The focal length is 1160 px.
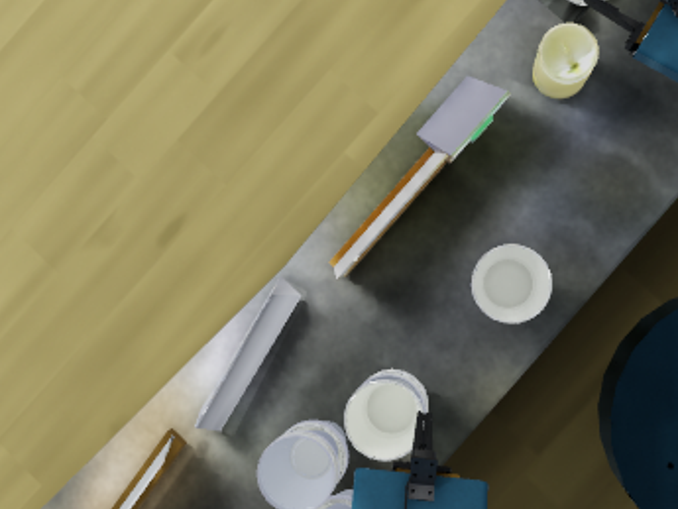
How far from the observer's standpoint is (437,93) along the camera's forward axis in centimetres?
161.5

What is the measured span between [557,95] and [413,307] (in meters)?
0.35

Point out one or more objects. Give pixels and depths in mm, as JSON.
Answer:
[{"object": "white folded sign", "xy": [285, 297], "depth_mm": 1590}]

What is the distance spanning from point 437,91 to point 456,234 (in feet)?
0.66

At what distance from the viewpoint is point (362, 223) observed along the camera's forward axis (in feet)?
5.32

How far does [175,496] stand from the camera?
1.64 meters

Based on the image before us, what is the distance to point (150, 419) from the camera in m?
1.65

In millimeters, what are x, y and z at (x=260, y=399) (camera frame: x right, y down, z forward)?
(-111, 205, 1632)

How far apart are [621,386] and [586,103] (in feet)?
3.01

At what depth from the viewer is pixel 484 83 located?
5.051ft

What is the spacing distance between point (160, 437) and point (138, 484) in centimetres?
7.9

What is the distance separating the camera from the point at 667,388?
2.33 m

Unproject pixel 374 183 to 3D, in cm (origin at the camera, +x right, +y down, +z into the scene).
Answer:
(4.9, -9.9, 162.2)

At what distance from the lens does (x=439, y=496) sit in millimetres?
1216

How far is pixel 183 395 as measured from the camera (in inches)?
64.75
